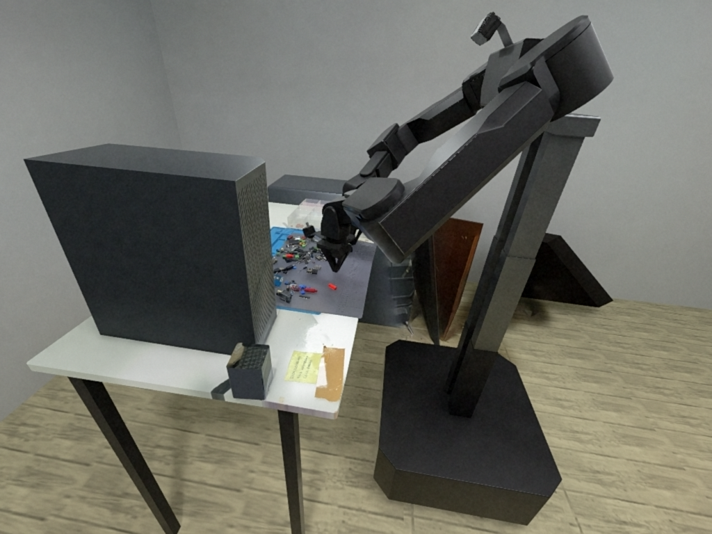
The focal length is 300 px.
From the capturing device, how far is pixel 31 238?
1.32 metres

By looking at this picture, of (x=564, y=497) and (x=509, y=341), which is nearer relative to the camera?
(x=564, y=497)

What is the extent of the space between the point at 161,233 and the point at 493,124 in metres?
0.55

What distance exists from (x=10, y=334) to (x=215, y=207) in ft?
5.06

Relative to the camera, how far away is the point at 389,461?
101.2 centimetres

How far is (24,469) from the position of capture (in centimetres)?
113.7

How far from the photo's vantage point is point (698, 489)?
122.4 centimetres

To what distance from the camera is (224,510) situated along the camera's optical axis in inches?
42.08

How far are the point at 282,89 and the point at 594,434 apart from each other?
253.4cm

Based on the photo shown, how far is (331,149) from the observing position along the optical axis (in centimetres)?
209.2

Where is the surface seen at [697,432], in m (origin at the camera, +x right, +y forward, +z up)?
(1.622, 1.439, -0.787)

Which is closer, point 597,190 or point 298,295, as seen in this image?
point 298,295

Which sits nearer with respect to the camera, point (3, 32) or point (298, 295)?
point (298, 295)

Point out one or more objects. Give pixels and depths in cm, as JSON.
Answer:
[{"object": "black computer case", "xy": [149, 272], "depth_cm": 53.6}, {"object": "grey work mat", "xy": [357, 272], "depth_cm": 90.2}]

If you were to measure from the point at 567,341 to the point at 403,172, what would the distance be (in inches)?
60.22

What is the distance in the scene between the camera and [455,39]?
5.630ft

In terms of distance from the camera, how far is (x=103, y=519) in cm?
102.7

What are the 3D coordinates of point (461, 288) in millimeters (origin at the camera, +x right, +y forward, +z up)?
(585, 1683, -122)
